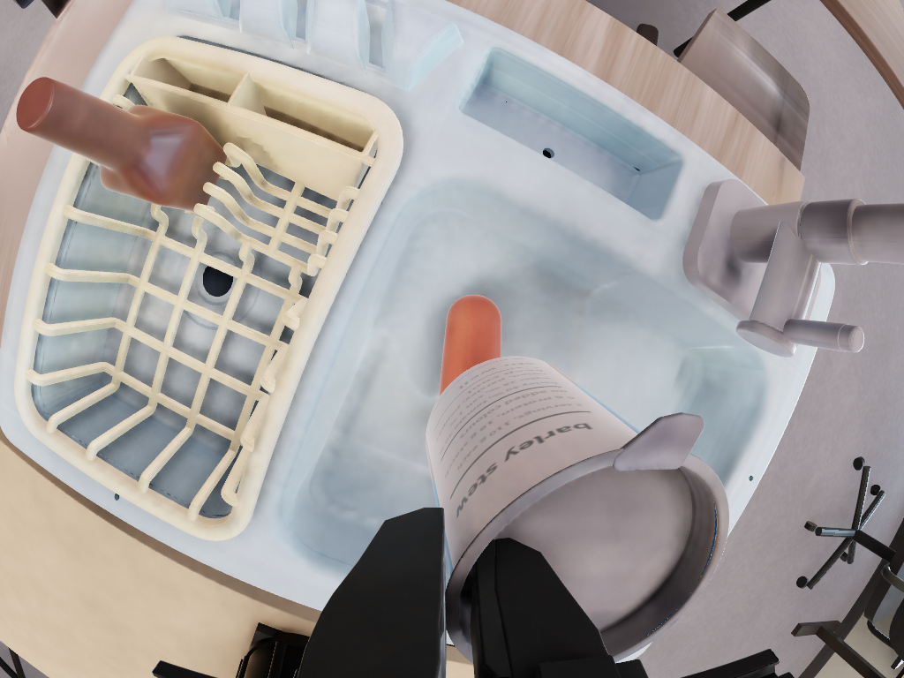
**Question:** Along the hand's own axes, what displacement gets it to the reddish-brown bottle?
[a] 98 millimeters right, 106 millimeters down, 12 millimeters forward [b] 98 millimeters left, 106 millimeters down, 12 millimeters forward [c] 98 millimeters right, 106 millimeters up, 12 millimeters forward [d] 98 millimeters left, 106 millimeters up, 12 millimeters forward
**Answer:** [d]

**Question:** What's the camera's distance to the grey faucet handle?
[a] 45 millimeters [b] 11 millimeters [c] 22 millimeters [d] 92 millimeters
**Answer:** [d]

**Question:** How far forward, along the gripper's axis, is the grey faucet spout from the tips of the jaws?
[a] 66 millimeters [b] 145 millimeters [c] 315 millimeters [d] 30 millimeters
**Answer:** [d]

